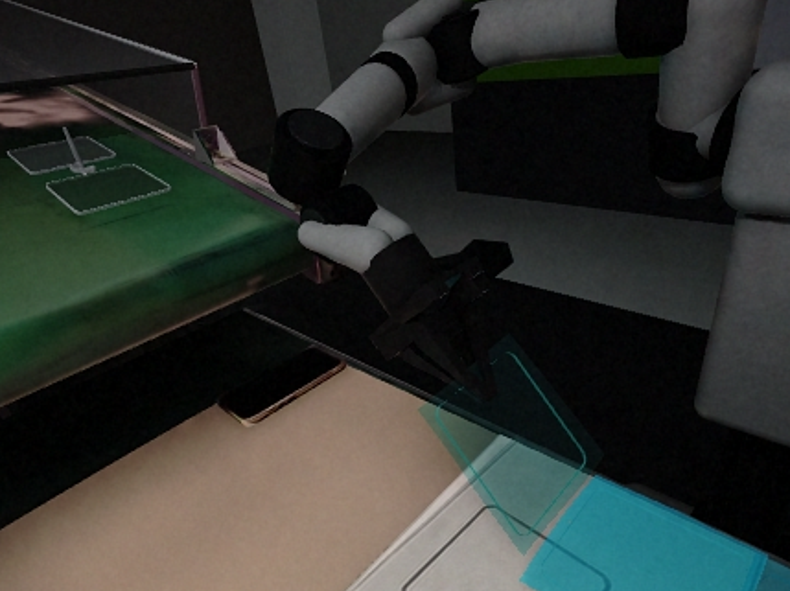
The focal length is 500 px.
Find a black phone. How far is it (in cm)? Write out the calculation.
Position in the image: (251, 394)
Edge pixels: (229, 414), (336, 354)
Span in pixels = sqrt((336 - 229)**2 + (414 - 354)**2) = 123 px
Actual span ~ 15.7 cm
Distance = focal length * actual span / span in pixels = 500 * 15.7 / 123 = 63.8 cm
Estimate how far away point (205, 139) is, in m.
0.66
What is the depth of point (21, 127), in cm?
77.8
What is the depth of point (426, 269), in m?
0.39
